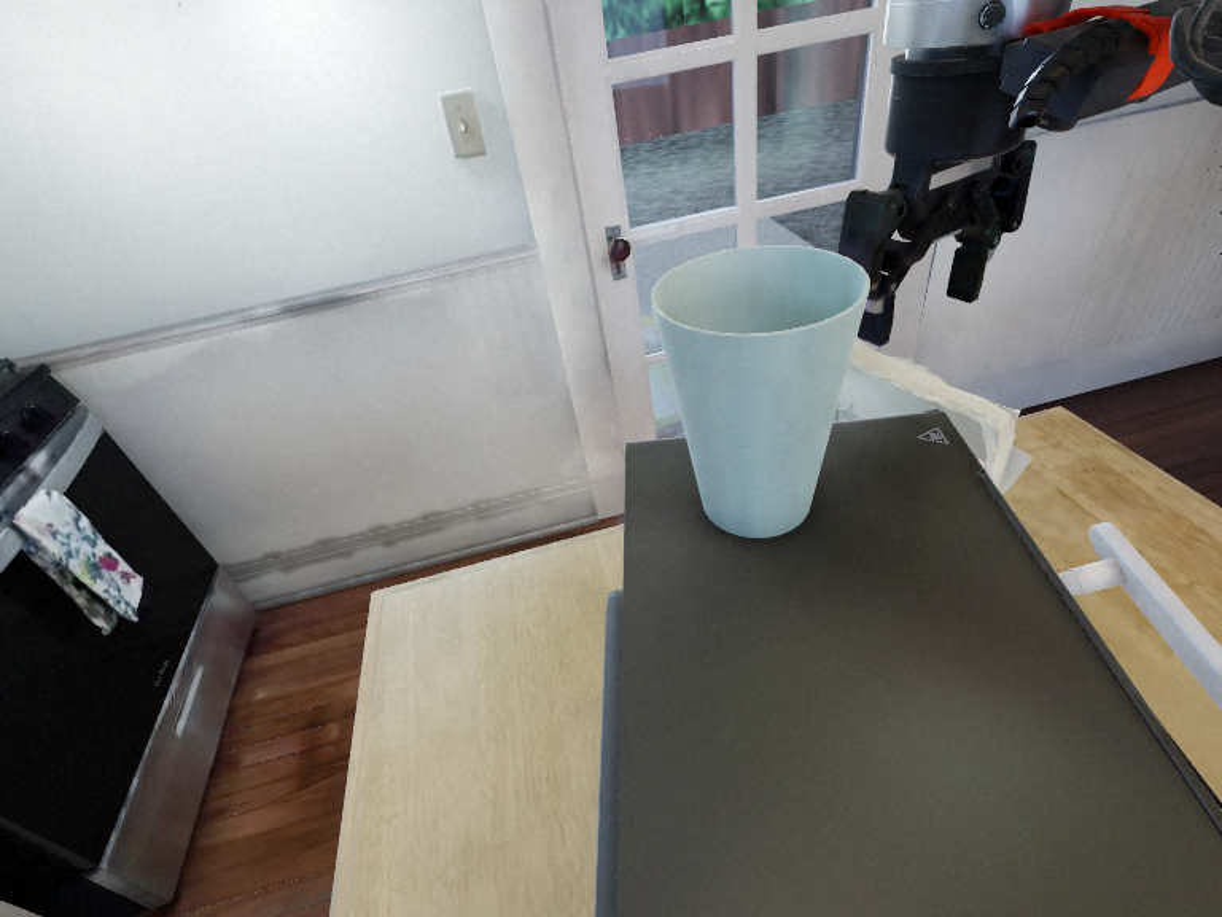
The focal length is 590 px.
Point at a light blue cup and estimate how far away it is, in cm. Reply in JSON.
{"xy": [739, 338], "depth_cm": 22.4}
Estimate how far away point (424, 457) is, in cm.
167.9
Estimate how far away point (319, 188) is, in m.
1.242
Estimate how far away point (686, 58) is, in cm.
124.1
